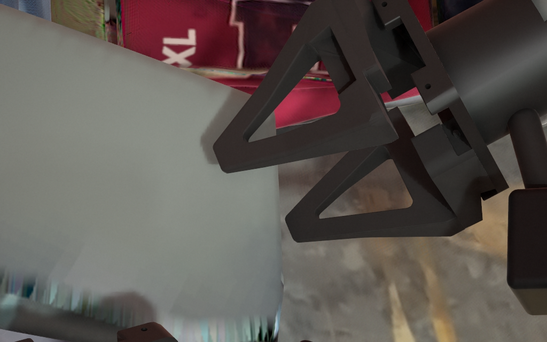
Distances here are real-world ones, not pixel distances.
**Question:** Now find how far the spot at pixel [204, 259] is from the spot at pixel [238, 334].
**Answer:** 0.038 m or so.

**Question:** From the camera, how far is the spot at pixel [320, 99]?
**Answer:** Around 0.845 m.

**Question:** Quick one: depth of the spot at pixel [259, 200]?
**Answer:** Its depth is about 0.574 m.

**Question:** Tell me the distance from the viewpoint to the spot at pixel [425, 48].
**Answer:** Close to 0.513 m.

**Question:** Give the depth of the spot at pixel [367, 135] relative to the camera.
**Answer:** Around 0.502 m.

